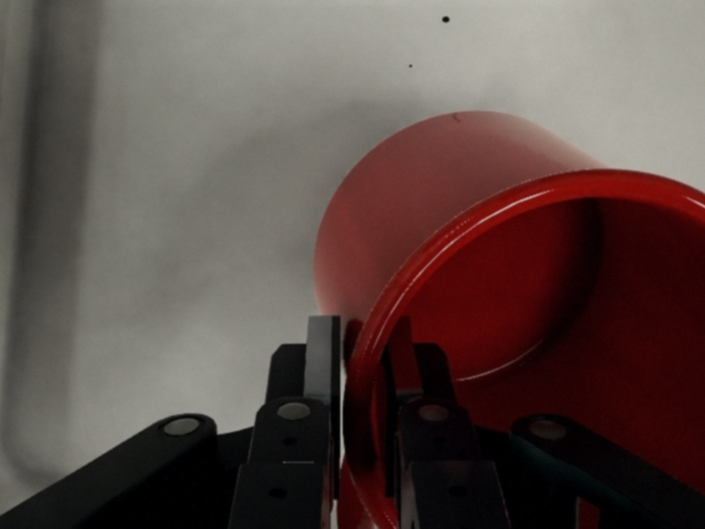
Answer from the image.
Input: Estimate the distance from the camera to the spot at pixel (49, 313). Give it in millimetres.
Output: 307
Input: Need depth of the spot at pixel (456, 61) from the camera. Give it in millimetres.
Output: 295
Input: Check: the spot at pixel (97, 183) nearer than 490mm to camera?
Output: yes
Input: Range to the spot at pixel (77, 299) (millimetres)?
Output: 306
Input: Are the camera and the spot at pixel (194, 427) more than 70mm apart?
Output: yes
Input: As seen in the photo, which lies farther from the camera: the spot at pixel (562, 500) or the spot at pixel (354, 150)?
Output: spot at pixel (354, 150)
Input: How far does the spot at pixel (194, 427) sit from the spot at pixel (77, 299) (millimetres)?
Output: 156
